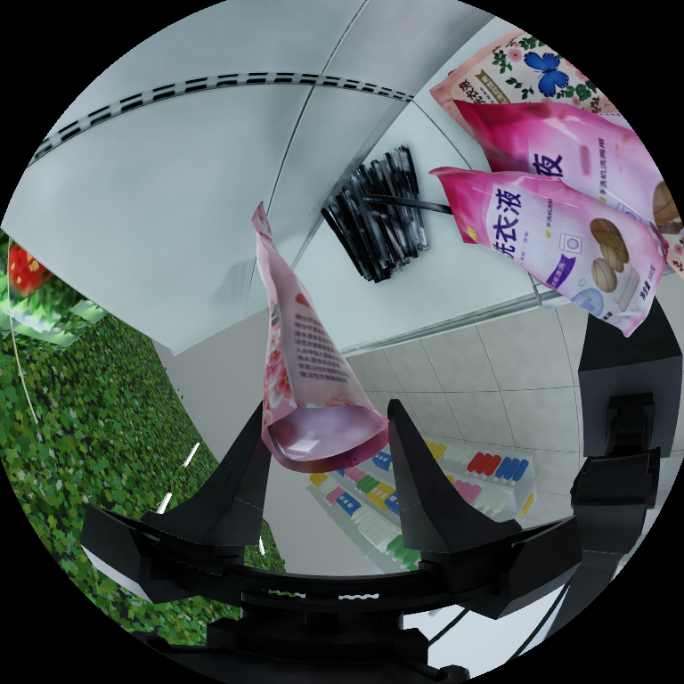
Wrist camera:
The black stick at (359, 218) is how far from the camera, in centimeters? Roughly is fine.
34 centimeters
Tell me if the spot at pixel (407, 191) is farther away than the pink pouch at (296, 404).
Yes
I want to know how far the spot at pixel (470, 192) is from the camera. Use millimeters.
167 millimeters
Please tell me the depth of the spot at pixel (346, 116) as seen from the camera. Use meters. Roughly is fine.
0.20 meters
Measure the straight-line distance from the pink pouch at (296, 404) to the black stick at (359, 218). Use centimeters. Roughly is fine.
34 centimeters
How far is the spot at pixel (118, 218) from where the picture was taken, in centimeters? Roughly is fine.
16 centimeters
